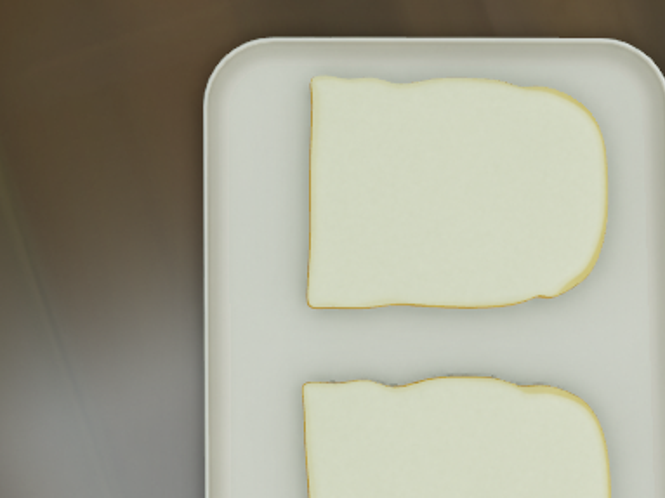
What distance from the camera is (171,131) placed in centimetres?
59.0

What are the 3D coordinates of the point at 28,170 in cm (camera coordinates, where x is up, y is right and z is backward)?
(3.7, -14.3, -58.5)

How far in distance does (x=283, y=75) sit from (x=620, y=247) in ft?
0.594

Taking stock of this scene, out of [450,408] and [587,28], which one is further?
[587,28]

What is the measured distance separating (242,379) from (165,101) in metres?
0.137

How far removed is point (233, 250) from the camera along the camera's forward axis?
0.581 meters

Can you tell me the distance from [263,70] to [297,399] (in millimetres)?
158

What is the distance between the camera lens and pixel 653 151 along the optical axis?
59.3 cm

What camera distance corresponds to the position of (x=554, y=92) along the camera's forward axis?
0.581 meters

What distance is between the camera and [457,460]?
22.03 inches

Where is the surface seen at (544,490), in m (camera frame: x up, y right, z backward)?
(-0.111, 0.097, -0.560)

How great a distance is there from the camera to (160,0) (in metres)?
0.597

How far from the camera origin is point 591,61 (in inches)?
23.53

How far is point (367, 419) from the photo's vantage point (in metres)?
0.560

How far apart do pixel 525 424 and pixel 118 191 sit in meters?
0.220

